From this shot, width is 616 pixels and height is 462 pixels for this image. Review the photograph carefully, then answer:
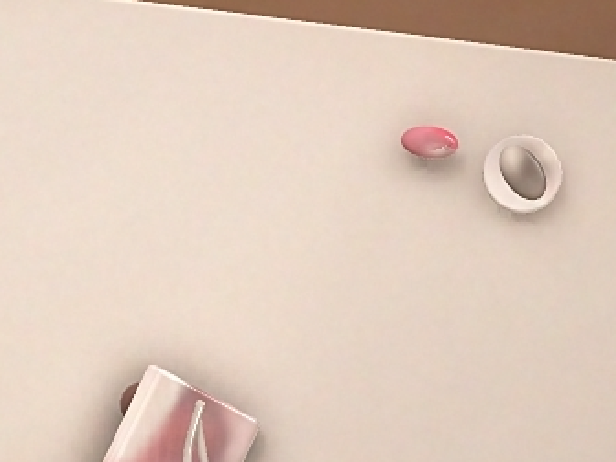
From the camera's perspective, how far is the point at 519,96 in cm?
79.8

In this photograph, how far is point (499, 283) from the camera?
79.2 centimetres

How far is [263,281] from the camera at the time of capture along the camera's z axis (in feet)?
2.590

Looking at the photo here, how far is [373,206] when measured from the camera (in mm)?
793

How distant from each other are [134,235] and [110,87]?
33 mm

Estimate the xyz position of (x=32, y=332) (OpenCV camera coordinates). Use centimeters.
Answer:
(-5.9, 2.2, 78.5)

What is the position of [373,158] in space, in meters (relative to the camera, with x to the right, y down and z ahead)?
(0.014, -0.016, 0.795)

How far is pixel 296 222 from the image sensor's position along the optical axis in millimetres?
792

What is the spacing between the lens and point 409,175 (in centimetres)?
79.4

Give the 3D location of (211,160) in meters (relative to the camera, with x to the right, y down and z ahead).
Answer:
(-0.021, -0.015, 0.793)

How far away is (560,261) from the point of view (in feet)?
2.603

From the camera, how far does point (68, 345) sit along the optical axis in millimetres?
785

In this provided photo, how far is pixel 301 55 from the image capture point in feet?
2.615
